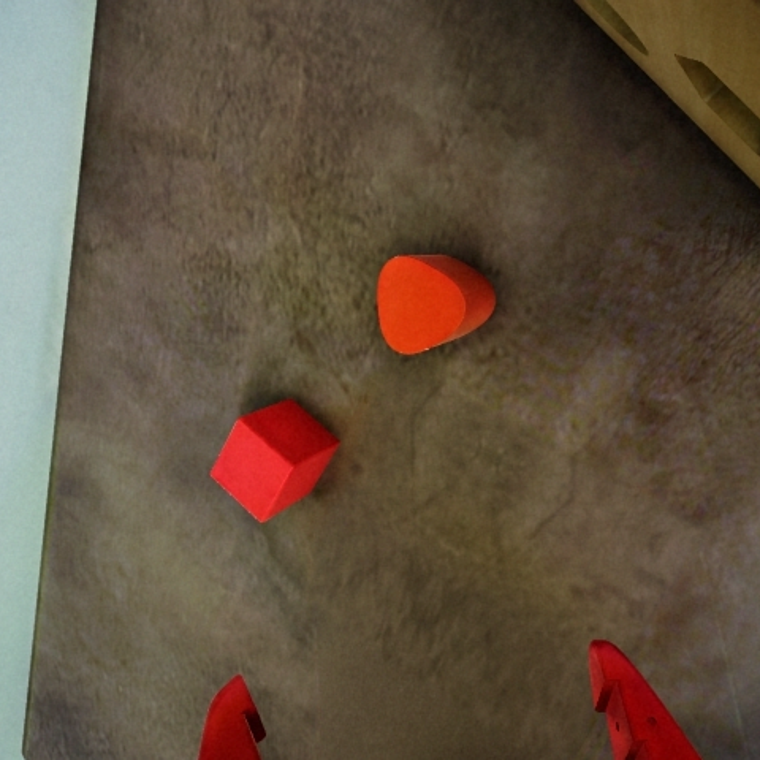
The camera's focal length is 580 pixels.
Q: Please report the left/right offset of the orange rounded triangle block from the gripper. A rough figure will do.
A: Left: 0.02m
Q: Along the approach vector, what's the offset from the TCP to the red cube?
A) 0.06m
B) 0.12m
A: B
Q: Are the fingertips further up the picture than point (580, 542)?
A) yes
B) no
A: B
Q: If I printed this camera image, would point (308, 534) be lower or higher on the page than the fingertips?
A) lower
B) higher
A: B
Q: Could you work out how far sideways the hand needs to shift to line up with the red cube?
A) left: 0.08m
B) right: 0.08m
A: A
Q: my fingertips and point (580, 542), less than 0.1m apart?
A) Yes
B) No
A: B
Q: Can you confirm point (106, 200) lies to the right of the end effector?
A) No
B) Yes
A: A
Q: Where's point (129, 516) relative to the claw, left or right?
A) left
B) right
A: A
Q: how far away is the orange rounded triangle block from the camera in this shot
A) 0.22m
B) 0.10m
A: A
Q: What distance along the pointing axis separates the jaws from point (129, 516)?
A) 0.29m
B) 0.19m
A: B
